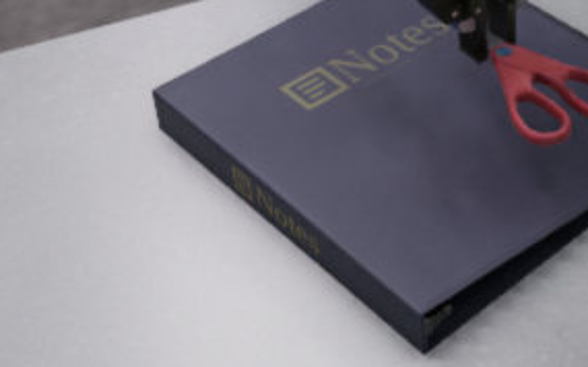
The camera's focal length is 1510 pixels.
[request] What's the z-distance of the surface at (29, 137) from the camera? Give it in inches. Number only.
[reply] 44.5
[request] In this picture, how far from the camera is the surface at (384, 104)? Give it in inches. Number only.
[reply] 41.1
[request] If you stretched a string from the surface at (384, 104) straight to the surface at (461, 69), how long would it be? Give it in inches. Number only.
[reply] 2.5
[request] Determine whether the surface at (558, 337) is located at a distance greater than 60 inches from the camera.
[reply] no
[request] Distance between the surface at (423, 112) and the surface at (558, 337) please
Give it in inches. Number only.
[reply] 7.7
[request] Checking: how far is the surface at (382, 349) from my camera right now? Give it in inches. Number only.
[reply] 36.7
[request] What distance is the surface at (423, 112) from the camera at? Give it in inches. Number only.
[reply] 40.7
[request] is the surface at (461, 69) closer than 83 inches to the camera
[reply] yes
